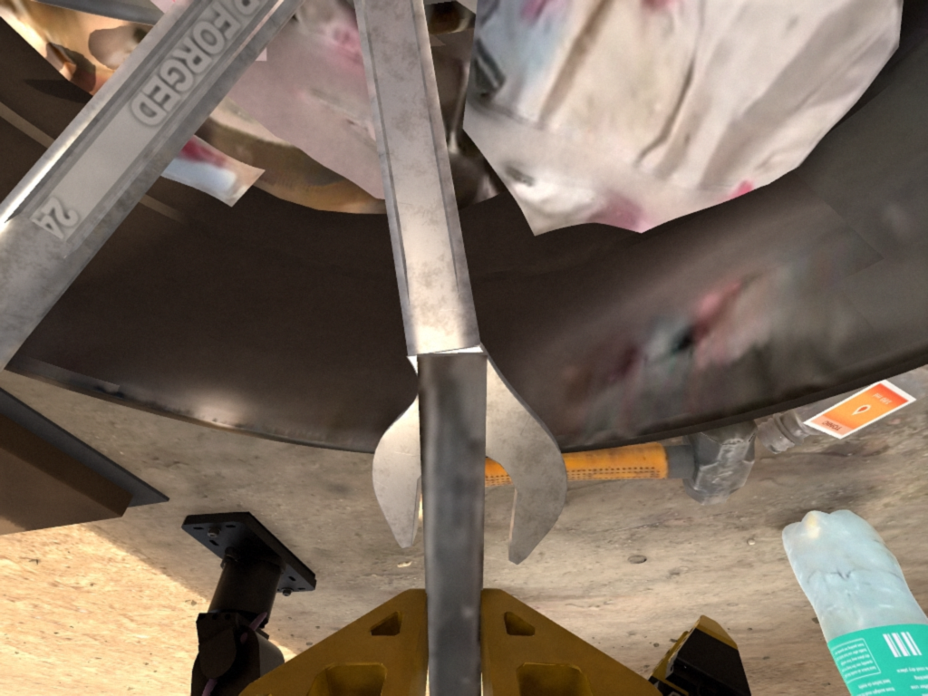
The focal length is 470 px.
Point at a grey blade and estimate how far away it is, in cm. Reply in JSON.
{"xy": [447, 533], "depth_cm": 8.9}
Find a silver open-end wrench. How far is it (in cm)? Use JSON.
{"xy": [520, 434], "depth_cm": 12.6}
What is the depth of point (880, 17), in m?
0.112
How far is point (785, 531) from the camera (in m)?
0.491
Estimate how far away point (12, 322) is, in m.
0.107
